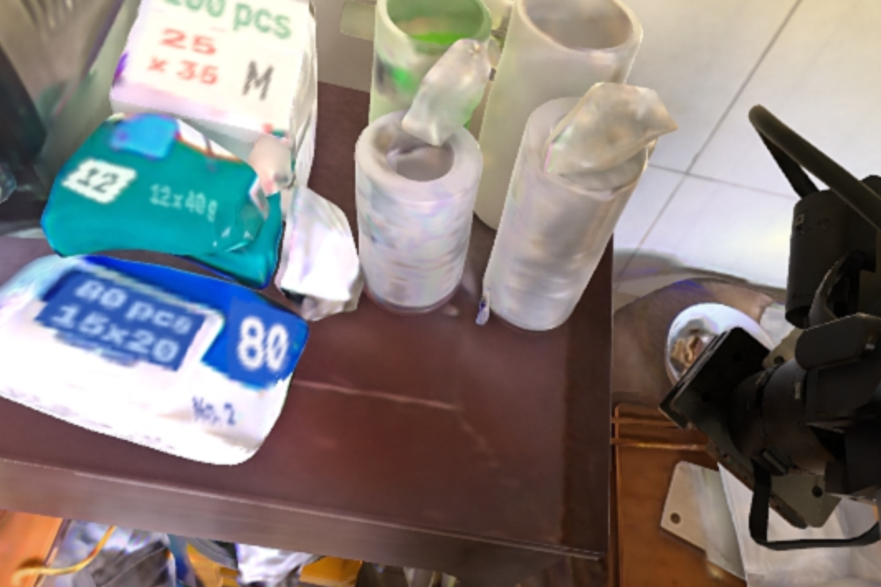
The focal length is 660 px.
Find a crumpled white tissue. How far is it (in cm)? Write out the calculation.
Pixel: (324, 273)
Opposite edges: (312, 320), (333, 203)
Size in pixels = √((333 - 312)² + (320 - 203)²) = 119 px
True size ≈ 8.2 cm
Depth = focal length · true size / size in pixels = 660 · 8.2 / 119 = 45.5 cm
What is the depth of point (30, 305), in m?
0.36
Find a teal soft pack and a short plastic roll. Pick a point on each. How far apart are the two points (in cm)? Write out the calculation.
Teal soft pack: pixel (111, 189), depth ≈ 37.6 cm
Short plastic roll: pixel (422, 192), depth ≈ 36.9 cm
Gap across the image ≈ 17.7 cm
Depth gap = 37.6 - 36.9 = 0.7 cm
Distance = √(gap across the image² + depth gap²) = √(17.7² + 0.7²) = 17.7 cm
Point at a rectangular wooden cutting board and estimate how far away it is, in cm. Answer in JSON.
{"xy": [657, 569], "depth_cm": 61.6}
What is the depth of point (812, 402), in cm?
25.5
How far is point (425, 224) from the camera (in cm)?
38.0
